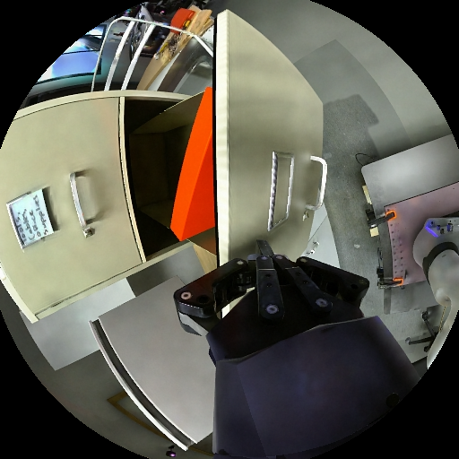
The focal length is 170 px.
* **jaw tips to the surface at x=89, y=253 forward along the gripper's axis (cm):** 6
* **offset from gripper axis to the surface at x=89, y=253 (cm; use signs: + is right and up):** [-30, -4]
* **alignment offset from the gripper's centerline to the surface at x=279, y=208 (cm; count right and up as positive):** [3, 4]
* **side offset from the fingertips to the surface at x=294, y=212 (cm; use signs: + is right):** 6
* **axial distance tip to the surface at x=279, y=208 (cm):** 3
